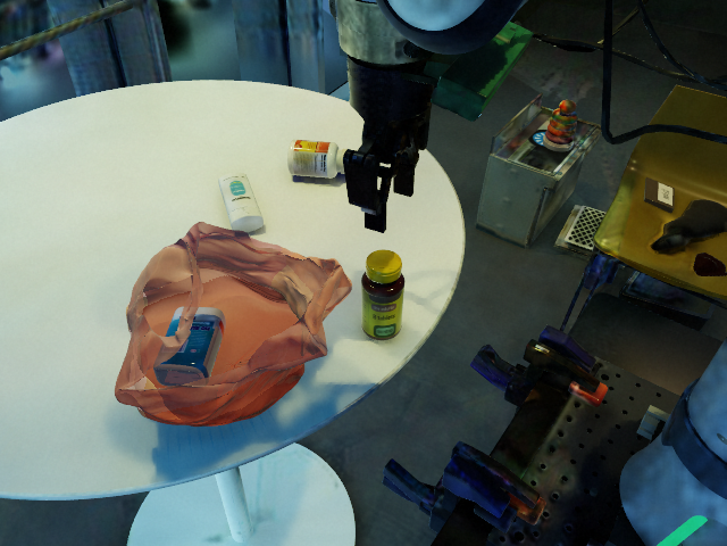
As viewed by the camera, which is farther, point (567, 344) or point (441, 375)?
point (441, 375)

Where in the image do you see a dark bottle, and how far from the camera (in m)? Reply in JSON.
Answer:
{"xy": [374, 315], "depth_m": 0.706}

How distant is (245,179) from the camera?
0.944 metres

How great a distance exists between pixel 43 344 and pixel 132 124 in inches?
20.86

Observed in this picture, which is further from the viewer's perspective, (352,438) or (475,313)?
(475,313)

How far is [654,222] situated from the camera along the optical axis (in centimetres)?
149.1

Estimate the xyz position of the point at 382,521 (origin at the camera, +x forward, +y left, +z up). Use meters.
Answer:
(1.660, -0.051, -0.671)

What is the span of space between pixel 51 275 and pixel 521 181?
188.6 cm

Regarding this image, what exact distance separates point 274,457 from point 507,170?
137.0cm

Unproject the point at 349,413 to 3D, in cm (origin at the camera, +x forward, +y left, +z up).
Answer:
(191.7, 4.4, -43.8)

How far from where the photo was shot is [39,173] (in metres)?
0.999

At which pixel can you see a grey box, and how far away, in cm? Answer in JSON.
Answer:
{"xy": [521, 159], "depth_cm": 235.3}

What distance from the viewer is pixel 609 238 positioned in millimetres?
1409

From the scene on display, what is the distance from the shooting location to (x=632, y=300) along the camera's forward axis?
2171 mm

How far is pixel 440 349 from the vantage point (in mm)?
2117

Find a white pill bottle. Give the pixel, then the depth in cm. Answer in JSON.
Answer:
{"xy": [300, 156], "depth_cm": 95.7}

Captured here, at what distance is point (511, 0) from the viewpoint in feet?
1.088

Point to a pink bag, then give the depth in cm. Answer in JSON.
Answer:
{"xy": [301, 298], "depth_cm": 69.1}

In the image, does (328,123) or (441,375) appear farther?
(441,375)

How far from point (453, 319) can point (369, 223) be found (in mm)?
1667

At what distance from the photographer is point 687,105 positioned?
1522mm
